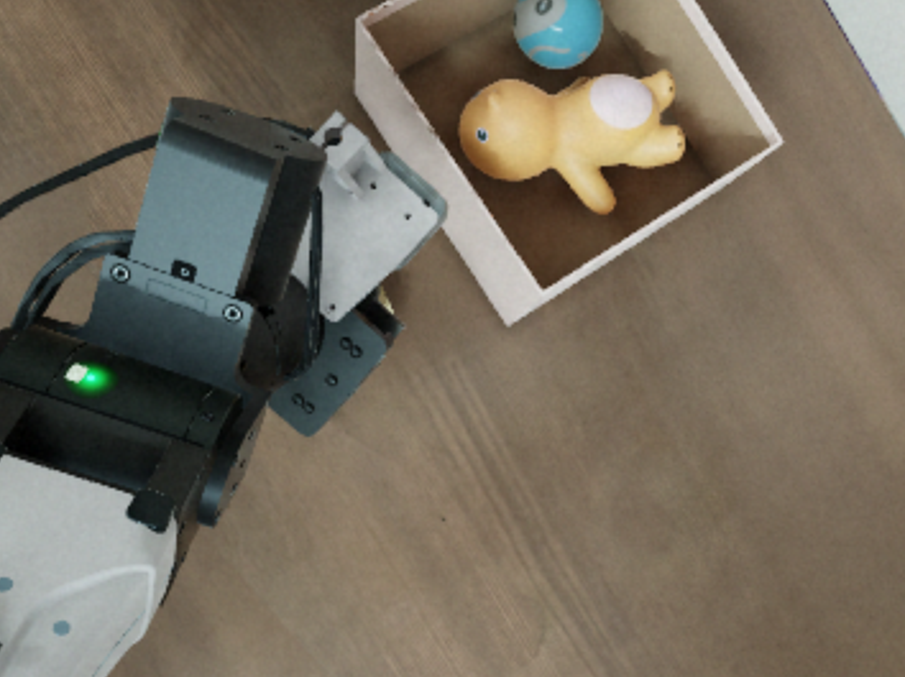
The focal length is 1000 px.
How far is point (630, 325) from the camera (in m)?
0.681
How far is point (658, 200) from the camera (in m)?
0.691
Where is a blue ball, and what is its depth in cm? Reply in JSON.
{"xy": [556, 26], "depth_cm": 62.8}
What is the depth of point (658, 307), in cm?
68.6
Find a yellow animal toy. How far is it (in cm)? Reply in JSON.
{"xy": [591, 118], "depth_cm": 61.4}
